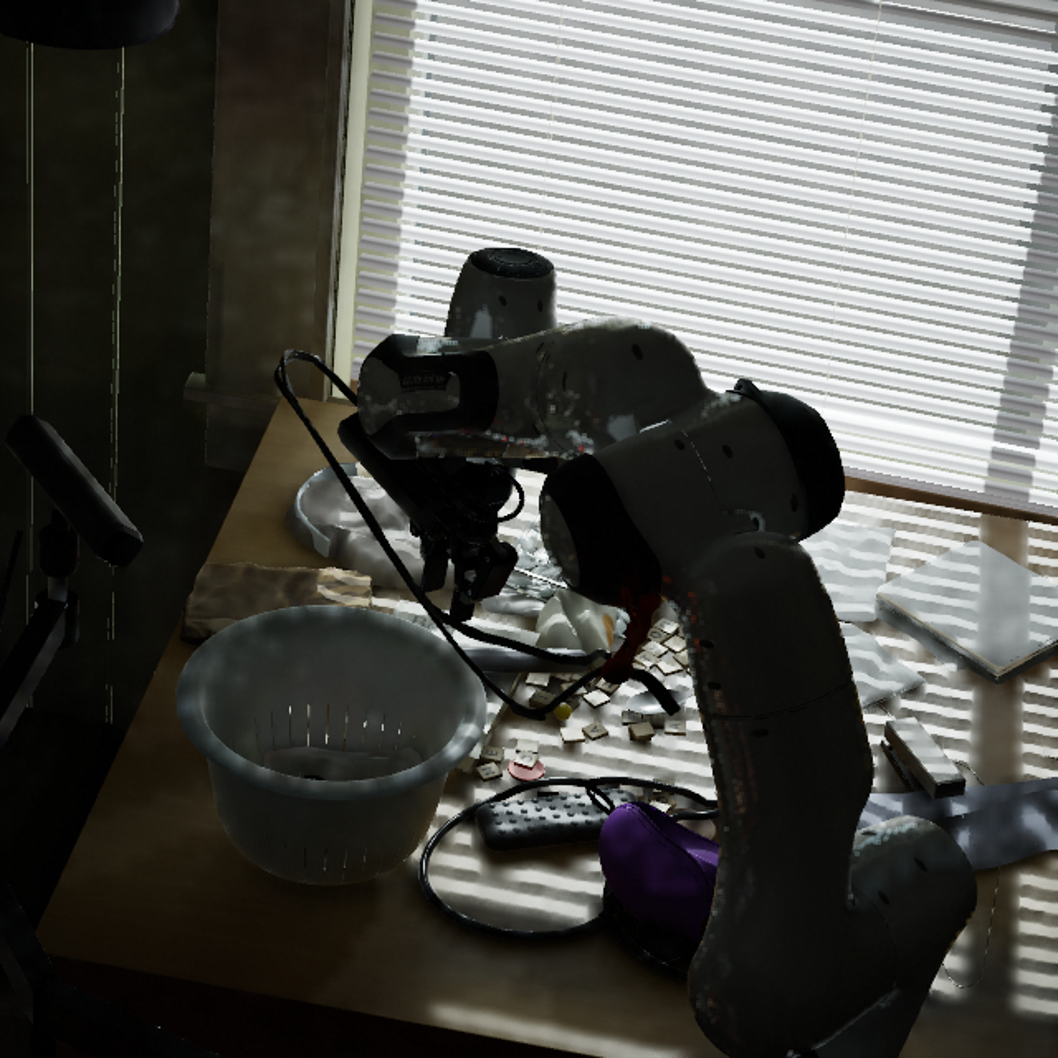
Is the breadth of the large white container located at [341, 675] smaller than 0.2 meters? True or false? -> false
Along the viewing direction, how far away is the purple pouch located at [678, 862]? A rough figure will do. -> 3.1 meters, roughly.
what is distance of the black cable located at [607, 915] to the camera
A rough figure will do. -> Approximately 3.1 meters.
